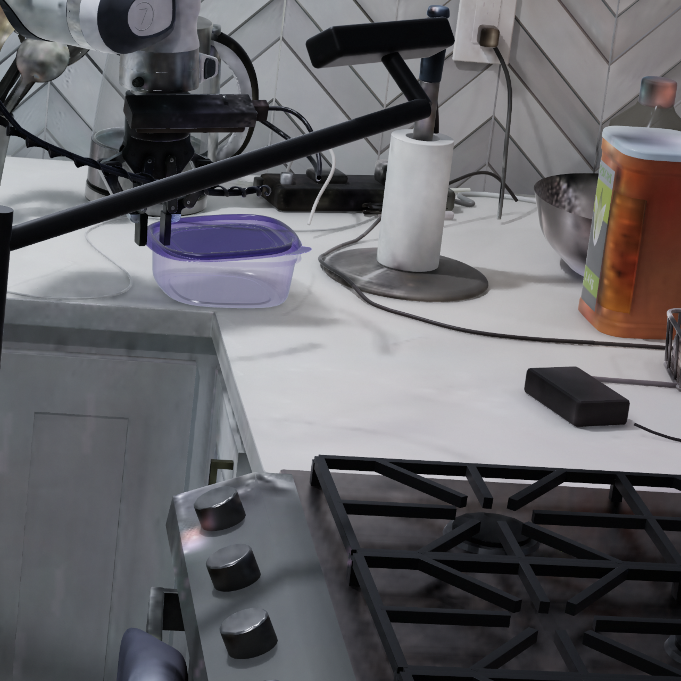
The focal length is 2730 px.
* **sensor-to-wire holder seen at (667,360) distance:** 3.05 m
* **sensor-to-thin charging cable seen at (24,295) distance:** 3.03 m
* **sensor-to-purple lid seen at (264,233) distance:** 3.15 m
* **sensor-to-black power adapter seen at (589,403) distance:** 2.80 m
* **sensor-to-paper towel roll seen at (412,196) distance:** 3.21 m
* **sensor-to-surface at (657,17) distance:** 3.67 m
* **the surface at (383,160) camera range:** 3.58 m
